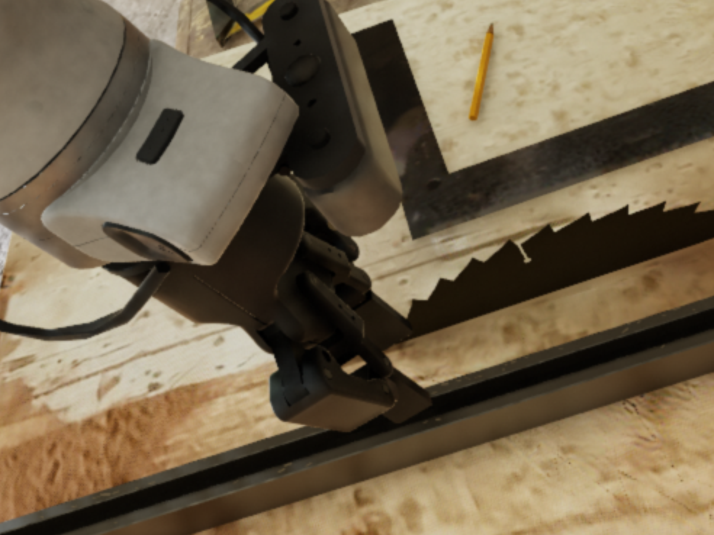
**Question:** please estimate depth for the circular saw blade near (468, 295)
Roughly is fine. Say it as you would aloud.
**Answer:** Fifty-seven centimetres.

**Question:** Estimate how far from the lens the yellow pencil near (485, 63) is. Roughly is fine. Say it as you would aloud.
**Answer:** Seventy-five centimetres.

**Question:** Is pixel (34, 281) nearer than 98 centimetres to the camera or not?
**Answer:** Yes.

**Question:** Tell me whether pixel (520, 490) is closer to the camera than pixel (28, 28).
**Answer:** No.

